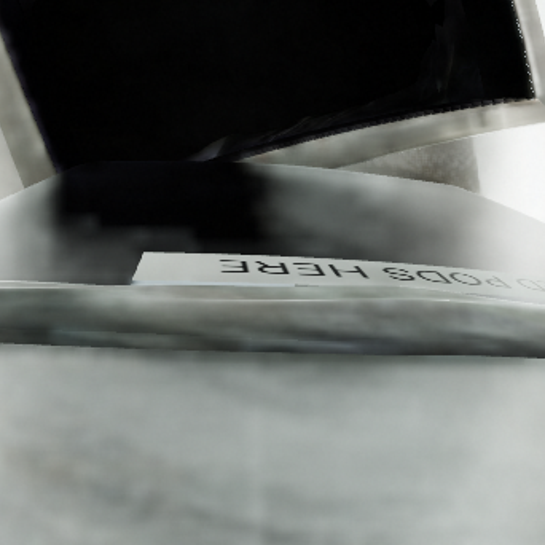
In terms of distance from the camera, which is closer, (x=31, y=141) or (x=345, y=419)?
(x=345, y=419)

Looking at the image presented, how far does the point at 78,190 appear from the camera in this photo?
4.66 inches

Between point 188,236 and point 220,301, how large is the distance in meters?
0.034

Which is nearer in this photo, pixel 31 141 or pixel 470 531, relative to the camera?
pixel 470 531

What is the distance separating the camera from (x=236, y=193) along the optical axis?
122 millimetres

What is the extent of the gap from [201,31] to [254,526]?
51.2cm

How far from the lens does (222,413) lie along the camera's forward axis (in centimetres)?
3.2

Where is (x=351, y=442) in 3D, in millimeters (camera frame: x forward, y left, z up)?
(30, -6, -12)

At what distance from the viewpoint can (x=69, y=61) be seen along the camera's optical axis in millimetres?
434

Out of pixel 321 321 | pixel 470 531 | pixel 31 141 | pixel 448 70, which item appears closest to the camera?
pixel 470 531

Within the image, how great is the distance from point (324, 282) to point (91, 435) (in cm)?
3.8

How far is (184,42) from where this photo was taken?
448mm

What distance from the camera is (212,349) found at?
0.134 ft

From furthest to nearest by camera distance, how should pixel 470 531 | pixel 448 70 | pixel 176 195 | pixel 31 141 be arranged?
1. pixel 448 70
2. pixel 31 141
3. pixel 176 195
4. pixel 470 531

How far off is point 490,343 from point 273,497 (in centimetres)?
3.1

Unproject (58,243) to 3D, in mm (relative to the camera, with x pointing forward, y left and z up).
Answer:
(69, 35, 6)

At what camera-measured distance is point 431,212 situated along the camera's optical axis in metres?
0.126

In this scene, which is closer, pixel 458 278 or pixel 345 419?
pixel 345 419

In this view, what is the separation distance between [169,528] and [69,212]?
3.31 inches

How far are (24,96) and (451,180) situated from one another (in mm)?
214

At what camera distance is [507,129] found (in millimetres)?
218

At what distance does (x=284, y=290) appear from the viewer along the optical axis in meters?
0.049

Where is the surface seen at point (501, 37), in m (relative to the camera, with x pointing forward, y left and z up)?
(0.221, -0.136, 0.138)
